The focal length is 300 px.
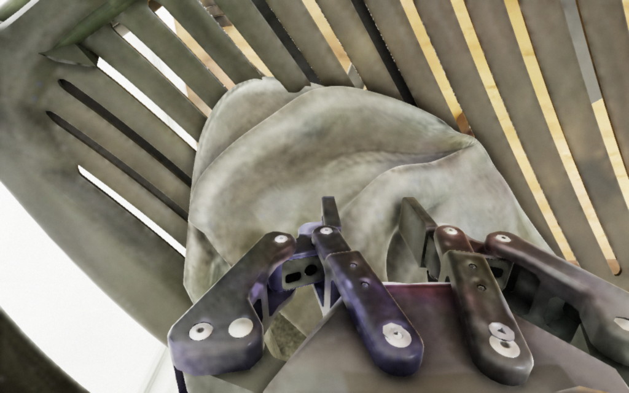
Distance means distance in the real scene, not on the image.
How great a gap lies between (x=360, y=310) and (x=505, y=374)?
0.108 ft

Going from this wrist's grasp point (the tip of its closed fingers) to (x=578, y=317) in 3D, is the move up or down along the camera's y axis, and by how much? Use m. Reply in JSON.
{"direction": "down", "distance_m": 0.033}

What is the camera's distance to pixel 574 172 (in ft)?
2.42

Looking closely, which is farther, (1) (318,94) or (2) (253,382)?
(1) (318,94)

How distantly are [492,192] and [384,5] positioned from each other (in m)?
0.14

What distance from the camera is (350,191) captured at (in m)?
0.22

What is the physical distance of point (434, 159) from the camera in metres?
0.22

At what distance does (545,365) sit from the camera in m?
0.07

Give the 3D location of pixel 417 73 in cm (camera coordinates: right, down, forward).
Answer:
(7.2, -8.6, 20.8)

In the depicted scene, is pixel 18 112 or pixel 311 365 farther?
pixel 18 112

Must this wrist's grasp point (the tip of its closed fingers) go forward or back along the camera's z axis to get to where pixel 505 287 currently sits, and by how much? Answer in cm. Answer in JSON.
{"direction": "back", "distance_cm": 4.5}

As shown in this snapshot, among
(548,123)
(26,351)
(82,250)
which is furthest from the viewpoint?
(548,123)

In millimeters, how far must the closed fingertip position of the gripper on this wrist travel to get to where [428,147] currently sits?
84

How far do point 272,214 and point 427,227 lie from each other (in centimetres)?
12.0

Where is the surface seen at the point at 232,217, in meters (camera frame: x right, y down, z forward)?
(-0.058, 0.015, 0.213)

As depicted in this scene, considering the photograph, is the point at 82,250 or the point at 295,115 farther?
the point at 82,250

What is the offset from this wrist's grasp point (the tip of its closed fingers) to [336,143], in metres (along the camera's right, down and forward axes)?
(-0.014, -0.046, 0.037)

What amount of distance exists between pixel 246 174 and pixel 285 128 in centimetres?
4.4

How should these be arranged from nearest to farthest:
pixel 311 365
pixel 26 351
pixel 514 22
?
pixel 311 365 → pixel 26 351 → pixel 514 22

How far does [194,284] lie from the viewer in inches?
8.65

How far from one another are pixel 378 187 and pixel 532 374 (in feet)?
0.38

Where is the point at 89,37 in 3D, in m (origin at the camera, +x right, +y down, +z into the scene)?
(-0.128, -0.090, 0.170)

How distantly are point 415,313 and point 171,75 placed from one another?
2.242ft

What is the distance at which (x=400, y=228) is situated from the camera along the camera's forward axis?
17.1 cm

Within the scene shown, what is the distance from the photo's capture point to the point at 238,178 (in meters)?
0.20

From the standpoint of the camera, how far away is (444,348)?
73 mm

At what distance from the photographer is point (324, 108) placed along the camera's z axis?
0.609ft
